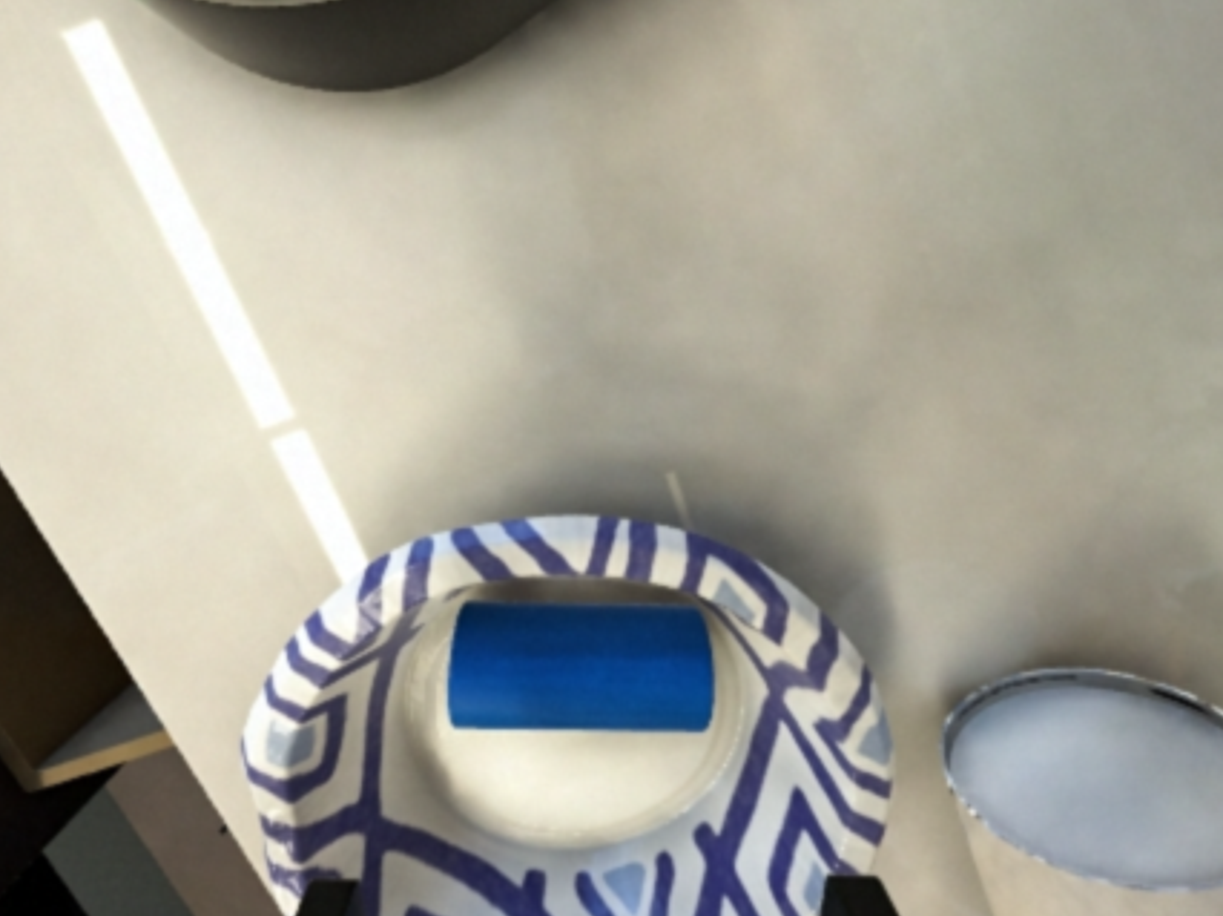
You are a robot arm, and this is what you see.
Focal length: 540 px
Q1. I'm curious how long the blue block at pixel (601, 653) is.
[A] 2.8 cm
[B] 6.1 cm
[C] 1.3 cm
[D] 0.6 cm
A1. [B]

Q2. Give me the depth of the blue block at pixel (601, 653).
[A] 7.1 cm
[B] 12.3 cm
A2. [B]

